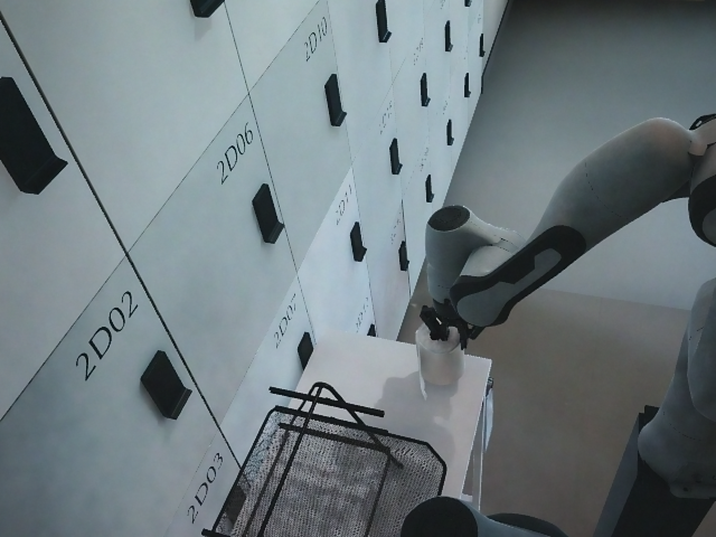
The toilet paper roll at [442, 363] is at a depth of 1.3 meters.
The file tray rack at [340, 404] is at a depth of 1.1 meters.
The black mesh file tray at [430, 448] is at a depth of 1.1 meters.
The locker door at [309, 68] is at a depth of 1.3 meters.
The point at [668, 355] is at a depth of 2.3 meters.
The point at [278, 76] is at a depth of 1.2 meters.
